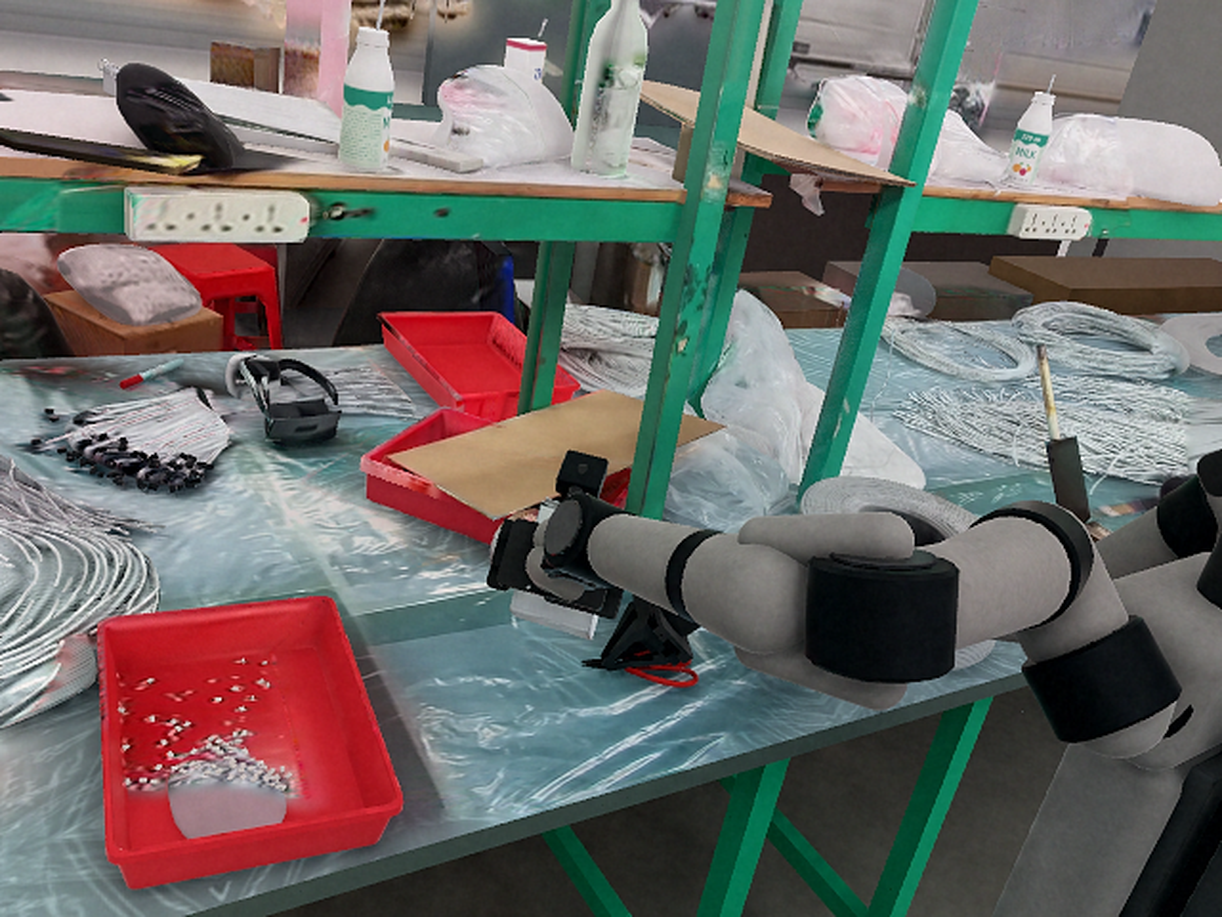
- the white cables at (188, 442) to the cardboard sheet at (753, 136) straight line: 0.92 metres
- farther target (the white cables at (188, 442), the red tray at (233, 694)): The white cables
- the red tray at (233, 694) span across: 0.25 metres
- depth reading for the cardboard sheet at (753, 136): 1.51 metres
